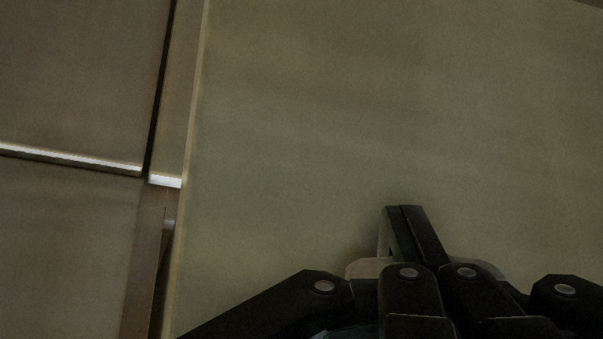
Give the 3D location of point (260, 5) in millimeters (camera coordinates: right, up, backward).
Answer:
(-14, 56, -209)

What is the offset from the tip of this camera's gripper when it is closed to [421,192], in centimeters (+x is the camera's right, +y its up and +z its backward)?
(1.1, 1.2, -2.1)

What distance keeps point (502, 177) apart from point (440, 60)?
0.162 ft

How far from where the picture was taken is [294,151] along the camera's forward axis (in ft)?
0.606

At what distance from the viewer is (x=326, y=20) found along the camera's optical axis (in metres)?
0.216

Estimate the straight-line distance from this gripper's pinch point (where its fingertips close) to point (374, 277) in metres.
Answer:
0.040

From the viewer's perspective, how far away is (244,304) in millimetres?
112

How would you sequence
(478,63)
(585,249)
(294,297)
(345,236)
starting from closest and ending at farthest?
(294,297), (345,236), (585,249), (478,63)

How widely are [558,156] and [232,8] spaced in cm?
12.6

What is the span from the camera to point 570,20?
262mm

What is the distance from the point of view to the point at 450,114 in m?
0.213

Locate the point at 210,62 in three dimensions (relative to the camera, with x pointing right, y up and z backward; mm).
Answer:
(-28, 33, -191)

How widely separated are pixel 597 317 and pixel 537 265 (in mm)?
84

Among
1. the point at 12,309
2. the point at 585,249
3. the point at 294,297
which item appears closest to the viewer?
the point at 294,297

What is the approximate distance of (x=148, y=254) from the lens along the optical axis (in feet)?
1.378

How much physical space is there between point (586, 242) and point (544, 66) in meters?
0.075

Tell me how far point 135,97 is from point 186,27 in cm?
8.5

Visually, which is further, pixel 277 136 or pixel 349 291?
pixel 277 136

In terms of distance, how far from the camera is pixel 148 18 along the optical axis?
0.491 meters

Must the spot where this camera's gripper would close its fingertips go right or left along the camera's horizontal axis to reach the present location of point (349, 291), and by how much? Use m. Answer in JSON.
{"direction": "left", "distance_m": 0.018}

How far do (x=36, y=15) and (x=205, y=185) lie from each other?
358 millimetres

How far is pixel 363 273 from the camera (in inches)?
5.34

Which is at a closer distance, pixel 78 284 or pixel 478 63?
pixel 478 63

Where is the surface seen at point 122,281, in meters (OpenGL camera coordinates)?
(-0.115, -0.072, -0.393)

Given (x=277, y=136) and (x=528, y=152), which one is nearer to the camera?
(x=277, y=136)

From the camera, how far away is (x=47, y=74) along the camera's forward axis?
0.439 meters

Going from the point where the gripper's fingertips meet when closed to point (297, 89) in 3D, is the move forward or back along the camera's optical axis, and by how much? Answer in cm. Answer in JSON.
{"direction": "forward", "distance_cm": 2.5}
